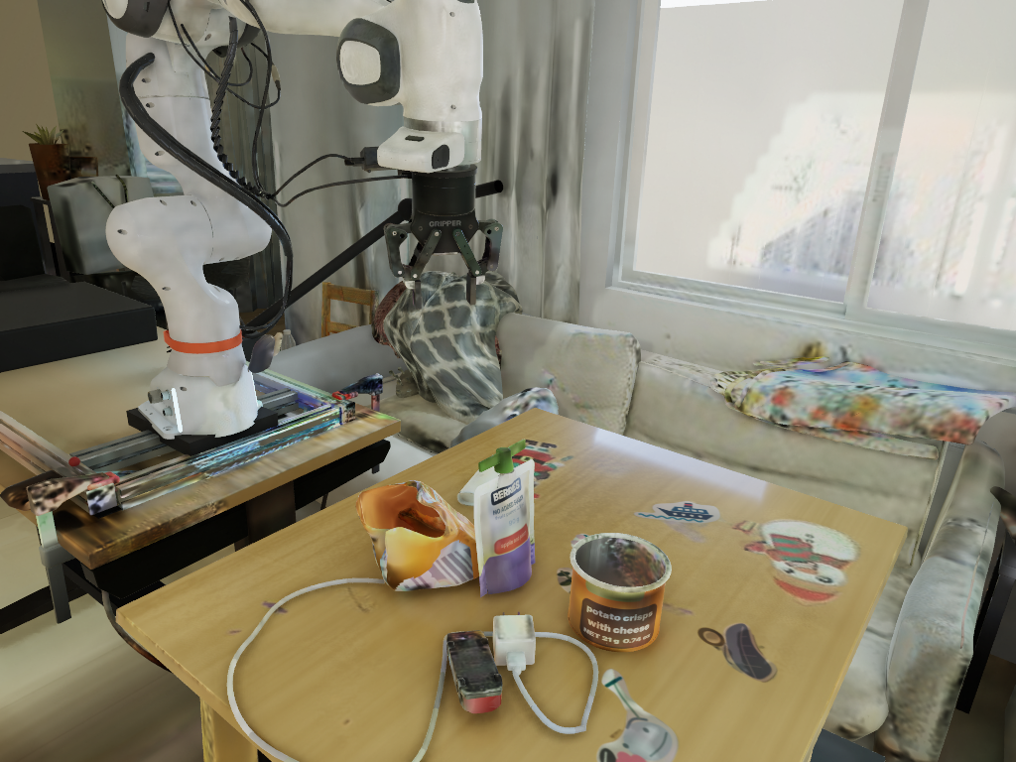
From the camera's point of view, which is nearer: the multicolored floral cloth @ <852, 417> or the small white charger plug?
The closer one is the small white charger plug.
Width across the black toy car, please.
Maybe 3.2 cm.
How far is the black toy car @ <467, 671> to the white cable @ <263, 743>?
It's about 14.3 cm.
